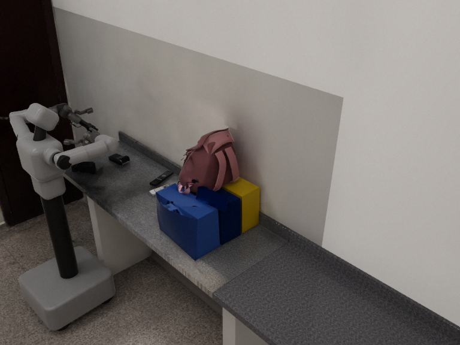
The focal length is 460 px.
Query: How long is the blue file box at (203, 236)? A rough figure will do. Don't use digits.
Result: Forty-five centimetres
Query: Estimate the camera's range to the black rounded block at (115, 157). A rough figure will do. Don't use digits.
Result: Three hundred twenty-nine centimetres
Query: What is the distance between the camera and the pink bag at (208, 162)? A rough figure will do. Don't use digits.
Result: Two hundred thirty-seven centimetres
